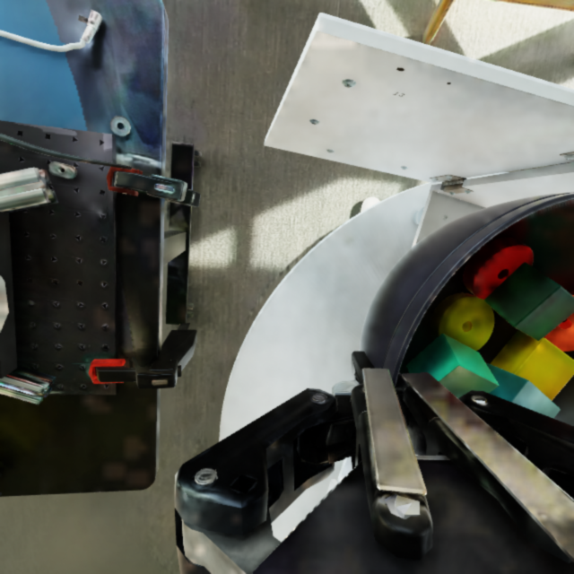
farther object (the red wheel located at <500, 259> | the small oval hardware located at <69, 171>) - the small oval hardware
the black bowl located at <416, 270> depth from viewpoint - 5.6 in
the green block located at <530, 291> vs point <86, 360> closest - the green block located at <530, 291>
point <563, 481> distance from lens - 4.0 in
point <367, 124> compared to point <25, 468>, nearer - point <367, 124>
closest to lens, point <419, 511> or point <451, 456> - point <419, 511>
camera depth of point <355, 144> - 14.4 in
